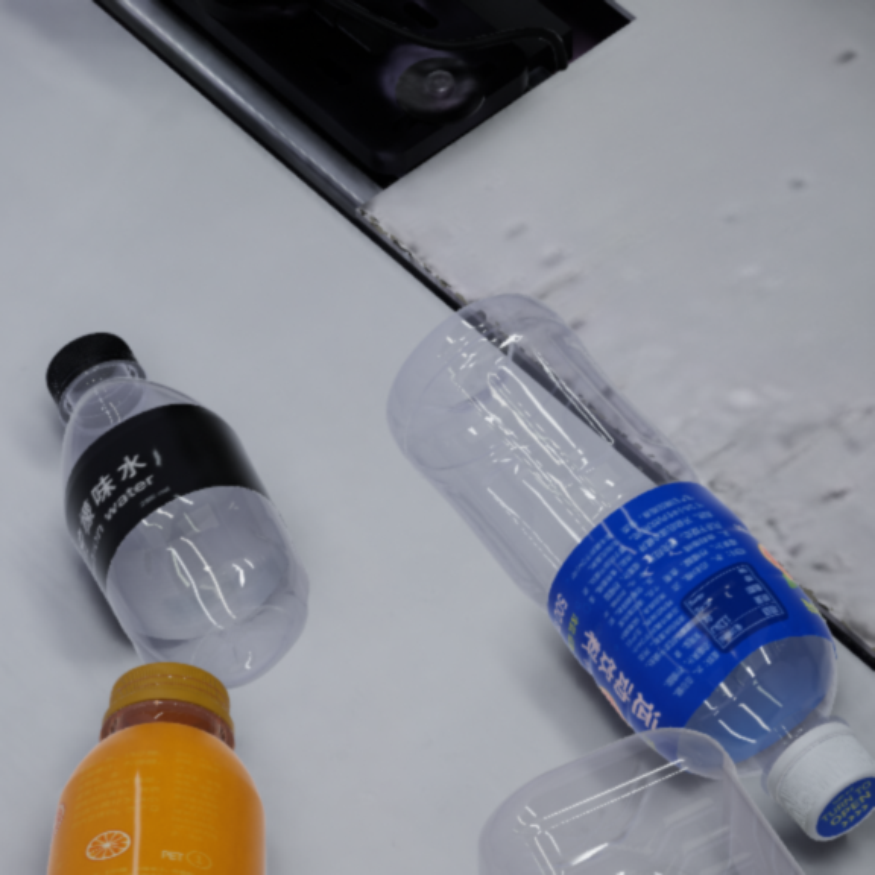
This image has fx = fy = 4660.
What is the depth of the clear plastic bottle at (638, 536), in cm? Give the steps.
Real span: about 6.3 cm
Edges: (548, 616), (700, 483)
Span in pixels = sqrt((700 - 548)^2 + (616 - 483)^2) = 202 px
Depth = focal length * real span / span in pixels = 4660 * 6.3 / 202 = 145.3 cm
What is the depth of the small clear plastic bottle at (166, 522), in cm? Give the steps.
Real span: about 6.1 cm
Edges: (88, 565), (258, 474)
Span in pixels = sqrt((258 - 88)^2 + (565 - 474)^2) = 193 px
Depth = focal length * real span / span in pixels = 4660 * 6.1 / 193 = 147.3 cm
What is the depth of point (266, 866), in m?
1.436
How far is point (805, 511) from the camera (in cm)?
150.6
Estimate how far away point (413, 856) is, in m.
1.436
